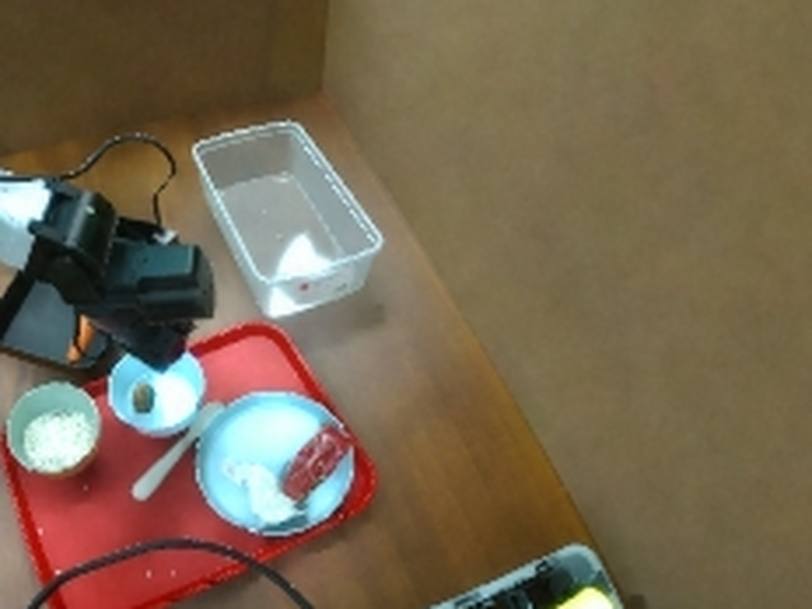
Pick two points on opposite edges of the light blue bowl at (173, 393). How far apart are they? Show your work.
Real size ~ 11.8 cm
Edges: (109, 395), (202, 395)
Apparent size = 202 - 109 = 93 px
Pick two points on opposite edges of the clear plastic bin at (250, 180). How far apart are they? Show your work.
Real size ~ 19.1 cm
Edges: (228, 241), (342, 184)
Apparent size = sqrt((342 - 228)**2 + (241 - 184)**2) = 127 px
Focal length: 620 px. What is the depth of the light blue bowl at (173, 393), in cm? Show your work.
Depth = focal length * real size / apparent size = 620 * 11.8 / 93 = 78.7 cm
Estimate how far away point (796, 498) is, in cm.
38.2
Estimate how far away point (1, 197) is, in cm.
43.9
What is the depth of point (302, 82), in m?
1.24
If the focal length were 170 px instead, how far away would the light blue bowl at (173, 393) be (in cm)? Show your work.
Depth = focal length * real size / apparent size = 170 * 11.8 / 93 = 21.6 cm
